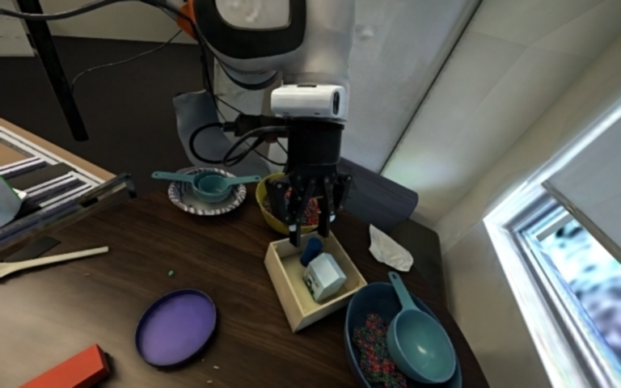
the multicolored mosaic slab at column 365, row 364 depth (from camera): 13 in
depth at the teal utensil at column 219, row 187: 20 in
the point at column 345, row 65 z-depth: 10 in
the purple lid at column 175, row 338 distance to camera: 11 in
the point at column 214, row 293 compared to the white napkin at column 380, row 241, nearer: the point at column 214, row 293
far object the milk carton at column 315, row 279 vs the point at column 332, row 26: the milk carton at column 315, row 279
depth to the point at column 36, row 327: 10 in
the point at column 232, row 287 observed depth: 14 in
